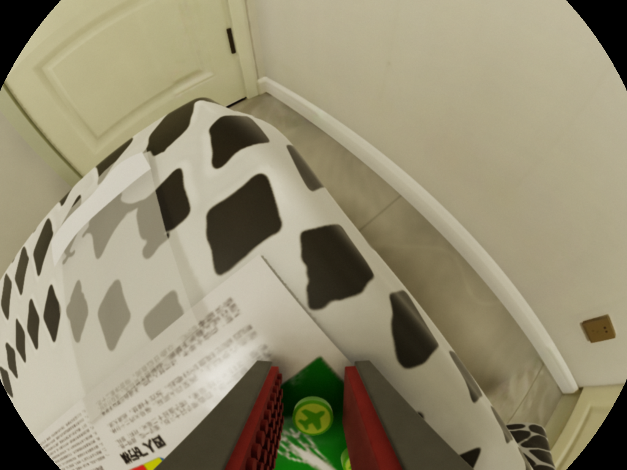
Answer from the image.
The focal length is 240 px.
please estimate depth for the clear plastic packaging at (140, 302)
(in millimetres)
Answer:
About 71mm from the camera.
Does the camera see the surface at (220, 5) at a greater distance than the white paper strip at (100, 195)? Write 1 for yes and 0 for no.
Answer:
1
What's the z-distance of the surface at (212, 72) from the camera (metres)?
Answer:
I'd estimate 0.742m.
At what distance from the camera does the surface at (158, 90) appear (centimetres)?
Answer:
Close to 64.3cm.
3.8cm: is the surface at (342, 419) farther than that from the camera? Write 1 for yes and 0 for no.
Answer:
1
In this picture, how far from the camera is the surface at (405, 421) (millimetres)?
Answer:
It's 30mm away.
